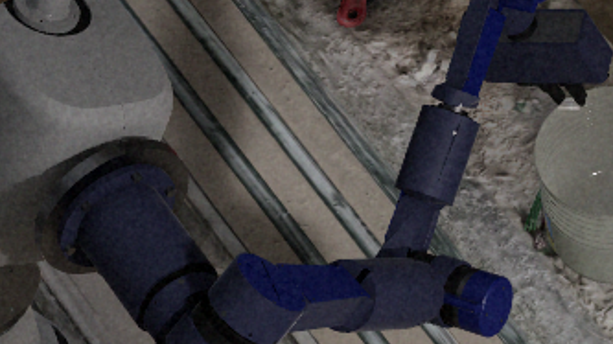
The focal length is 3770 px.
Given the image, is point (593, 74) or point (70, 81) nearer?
point (70, 81)

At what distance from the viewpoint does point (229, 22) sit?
4527 mm

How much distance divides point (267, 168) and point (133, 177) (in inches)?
28.40

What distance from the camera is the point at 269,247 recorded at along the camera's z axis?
4331mm

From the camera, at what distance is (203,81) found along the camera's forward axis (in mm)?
4480

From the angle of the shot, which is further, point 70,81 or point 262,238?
point 262,238

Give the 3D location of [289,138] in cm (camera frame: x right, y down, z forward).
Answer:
(-1.9, -3.9, 441.6)

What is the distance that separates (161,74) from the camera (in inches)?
147.70

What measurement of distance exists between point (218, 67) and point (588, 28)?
1.928 feet

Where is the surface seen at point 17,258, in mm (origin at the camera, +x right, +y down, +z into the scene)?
(-292, 88, 3823)

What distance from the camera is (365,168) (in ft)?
14.373

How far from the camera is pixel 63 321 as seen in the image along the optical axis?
4334 millimetres

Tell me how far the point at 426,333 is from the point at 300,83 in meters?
0.393

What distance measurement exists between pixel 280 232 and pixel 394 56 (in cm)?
29.4

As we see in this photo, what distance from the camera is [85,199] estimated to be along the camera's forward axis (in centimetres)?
367.3

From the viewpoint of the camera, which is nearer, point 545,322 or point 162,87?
point 162,87

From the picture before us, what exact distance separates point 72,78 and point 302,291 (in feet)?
1.037

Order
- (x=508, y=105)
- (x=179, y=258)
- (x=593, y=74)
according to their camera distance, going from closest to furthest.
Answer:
(x=179, y=258)
(x=593, y=74)
(x=508, y=105)

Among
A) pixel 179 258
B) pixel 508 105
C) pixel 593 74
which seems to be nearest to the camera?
pixel 179 258

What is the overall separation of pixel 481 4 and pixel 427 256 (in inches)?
10.72

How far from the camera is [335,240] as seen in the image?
4.324m

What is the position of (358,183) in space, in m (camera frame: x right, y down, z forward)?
(0.060, 0.013, 4.368)

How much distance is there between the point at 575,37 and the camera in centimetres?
405.9
